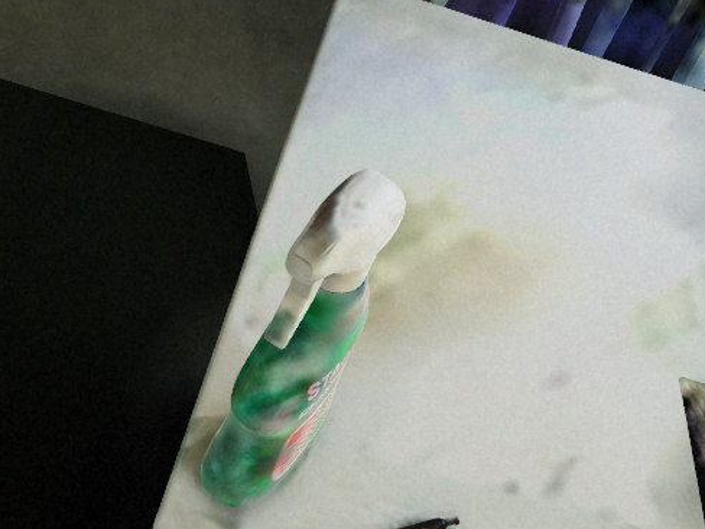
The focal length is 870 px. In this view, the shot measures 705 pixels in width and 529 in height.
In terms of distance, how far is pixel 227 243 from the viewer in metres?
1.978

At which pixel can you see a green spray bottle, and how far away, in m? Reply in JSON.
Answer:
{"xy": [256, 443], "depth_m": 0.525}

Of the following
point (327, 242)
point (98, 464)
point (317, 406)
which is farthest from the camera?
point (98, 464)

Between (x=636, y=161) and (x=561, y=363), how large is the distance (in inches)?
12.44

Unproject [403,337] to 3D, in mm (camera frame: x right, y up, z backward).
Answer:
(42, -60, -710)

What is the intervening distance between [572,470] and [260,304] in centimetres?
27.4

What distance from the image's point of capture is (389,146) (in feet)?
2.811

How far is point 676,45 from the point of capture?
56.26 inches

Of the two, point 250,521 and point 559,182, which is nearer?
point 250,521

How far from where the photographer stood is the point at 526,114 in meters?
0.948

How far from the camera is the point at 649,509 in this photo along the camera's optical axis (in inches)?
26.19

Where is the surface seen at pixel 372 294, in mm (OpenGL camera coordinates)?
(16, -25, -731)

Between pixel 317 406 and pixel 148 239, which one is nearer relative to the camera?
pixel 317 406

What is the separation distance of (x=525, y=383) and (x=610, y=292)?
15.2cm

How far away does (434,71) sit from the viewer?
37.66 inches

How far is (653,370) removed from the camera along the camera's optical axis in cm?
75.6

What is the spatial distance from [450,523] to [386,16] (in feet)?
2.015

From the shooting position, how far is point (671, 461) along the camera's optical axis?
69.9 centimetres
